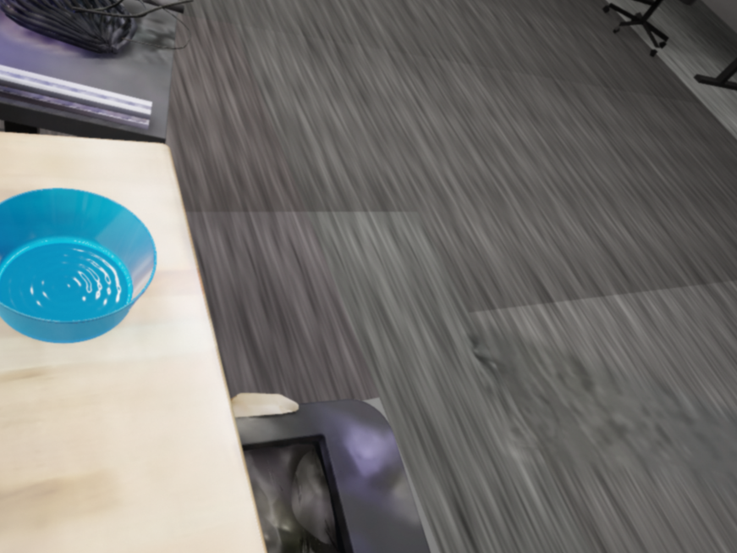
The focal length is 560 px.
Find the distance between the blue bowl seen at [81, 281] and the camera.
0.43 m
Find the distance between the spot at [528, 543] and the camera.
1.60 m
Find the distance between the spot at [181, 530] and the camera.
0.36 m
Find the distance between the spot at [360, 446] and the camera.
0.94 m
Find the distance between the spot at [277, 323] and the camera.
1.69 m
